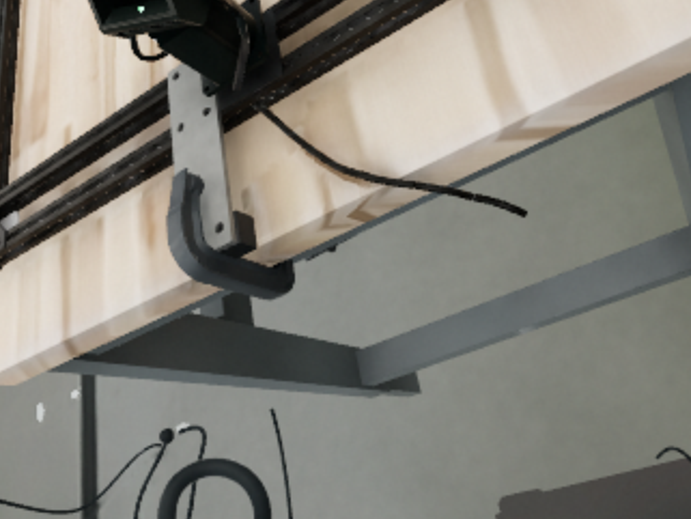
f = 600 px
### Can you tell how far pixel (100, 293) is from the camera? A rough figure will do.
~54 centimeters.

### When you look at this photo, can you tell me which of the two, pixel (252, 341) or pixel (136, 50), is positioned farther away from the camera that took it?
Pixel (252, 341).

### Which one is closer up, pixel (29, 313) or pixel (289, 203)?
Pixel (289, 203).

